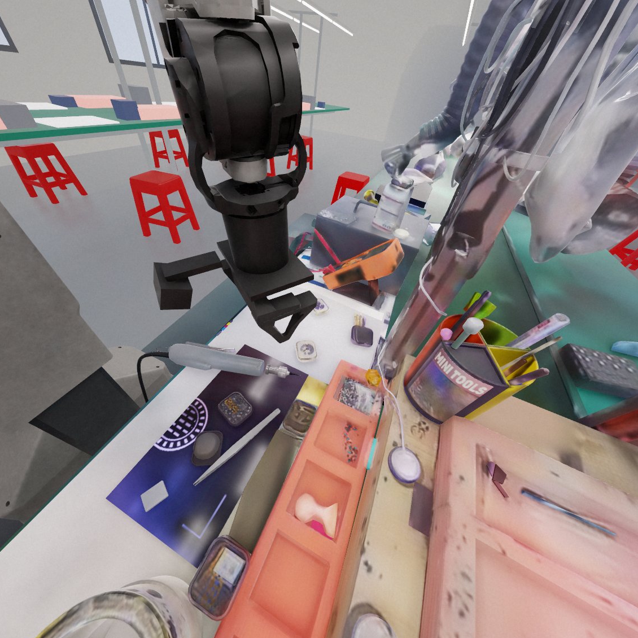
| the silver tweezers seen at (226, 458) camera depth | 28.8 cm. |
| the white charger puck seen at (405, 463) depth estimate | 26.2 cm. |
| the surface at (326, 460) z distance from camera | 29.2 cm. |
| line length the silver tweezers seen at (226, 458) to the surface at (384, 619) | 21.0 cm. |
| the surface at (284, 252) observed depth | 22.4 cm. |
| the surface at (419, 246) vs the surface at (622, 624) closest | The surface at (622, 624). |
